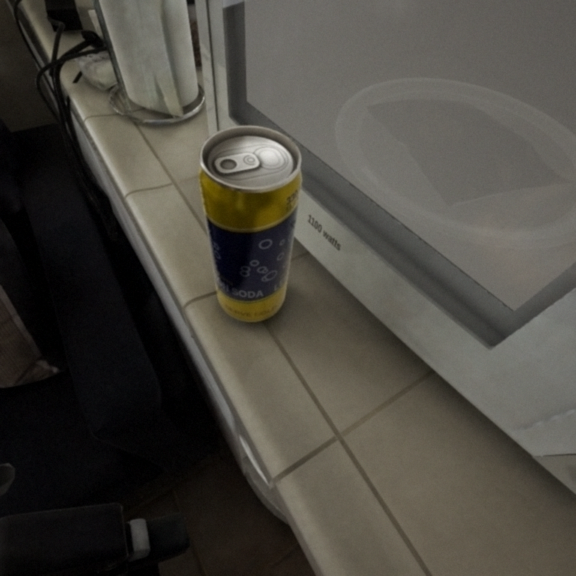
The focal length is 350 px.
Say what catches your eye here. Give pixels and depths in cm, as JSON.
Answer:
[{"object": "cords", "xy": [66, 114], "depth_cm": 48.4}, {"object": "paper towel roll", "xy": [156, 70], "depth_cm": 40.1}, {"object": "soda can", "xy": [241, 211], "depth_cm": 18.5}]

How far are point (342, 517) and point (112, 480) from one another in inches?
23.42

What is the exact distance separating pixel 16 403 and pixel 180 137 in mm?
651

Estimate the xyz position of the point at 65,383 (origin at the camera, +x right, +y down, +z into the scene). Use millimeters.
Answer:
(-470, 202, 732)

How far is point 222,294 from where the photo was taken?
0.888ft

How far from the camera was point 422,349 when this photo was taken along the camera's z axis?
262mm

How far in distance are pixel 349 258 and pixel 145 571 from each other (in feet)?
0.880

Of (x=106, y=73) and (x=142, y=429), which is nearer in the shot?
(x=106, y=73)

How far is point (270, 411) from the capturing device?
10.09 inches

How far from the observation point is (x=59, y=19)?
0.540 m

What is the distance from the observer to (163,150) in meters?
0.415

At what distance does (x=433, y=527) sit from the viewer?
0.744 ft

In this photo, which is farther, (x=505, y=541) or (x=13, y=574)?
(x=505, y=541)

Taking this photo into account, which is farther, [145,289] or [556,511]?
[145,289]

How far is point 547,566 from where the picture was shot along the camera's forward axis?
8.68 inches

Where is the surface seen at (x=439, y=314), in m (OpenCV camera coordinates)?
(0.101, 0.018, 0.230)

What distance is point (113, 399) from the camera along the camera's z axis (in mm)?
567

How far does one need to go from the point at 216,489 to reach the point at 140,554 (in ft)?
3.131
